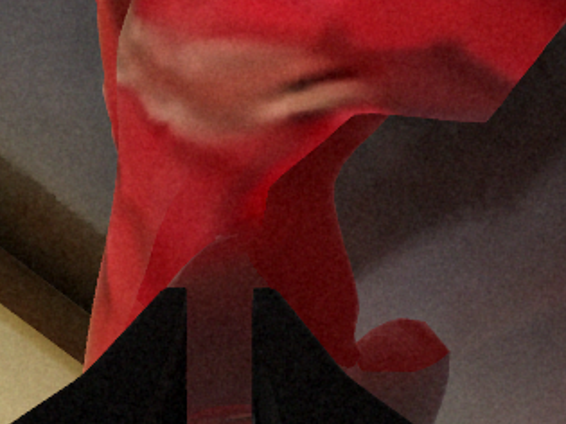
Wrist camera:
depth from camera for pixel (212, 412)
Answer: 12.6 centimeters.
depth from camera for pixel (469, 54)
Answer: 13.5 centimeters.
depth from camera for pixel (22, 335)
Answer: 22.4 centimeters.
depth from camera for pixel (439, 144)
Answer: 22.8 centimeters.
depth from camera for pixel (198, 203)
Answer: 14.4 centimeters.
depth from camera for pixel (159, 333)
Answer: 10.4 centimeters.
